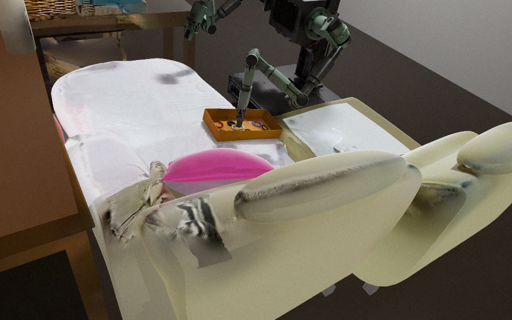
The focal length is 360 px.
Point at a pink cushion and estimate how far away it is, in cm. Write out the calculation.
Position in the image: (239, 168)
Edges: (168, 167), (267, 161)
Span in the image = sqrt((267 - 168)^2 + (167 - 161)^2) = 99 px
True span: about 35.3 cm
Distance from the camera = focal length * true span / span in the image = 360 * 35.3 / 99 = 128.4 cm
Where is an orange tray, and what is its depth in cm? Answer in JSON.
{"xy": [273, 128], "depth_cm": 194.7}
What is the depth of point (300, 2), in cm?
192.2
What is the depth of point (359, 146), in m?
1.88
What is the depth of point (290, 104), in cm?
181.4
